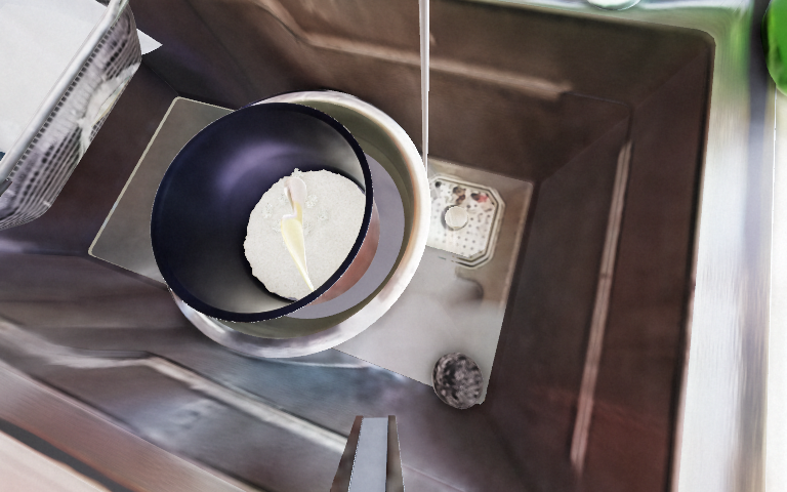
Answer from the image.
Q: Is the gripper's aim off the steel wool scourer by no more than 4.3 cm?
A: No
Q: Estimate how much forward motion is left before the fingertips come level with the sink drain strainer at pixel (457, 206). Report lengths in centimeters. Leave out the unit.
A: 22.0
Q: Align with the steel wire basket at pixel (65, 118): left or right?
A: left
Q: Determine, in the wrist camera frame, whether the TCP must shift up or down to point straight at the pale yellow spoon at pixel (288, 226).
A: up
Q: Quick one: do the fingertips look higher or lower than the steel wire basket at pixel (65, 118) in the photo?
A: Lower
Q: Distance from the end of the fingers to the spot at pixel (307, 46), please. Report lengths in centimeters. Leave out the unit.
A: 36.7
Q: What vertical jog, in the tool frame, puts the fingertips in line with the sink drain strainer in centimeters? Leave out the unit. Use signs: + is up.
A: +18.0
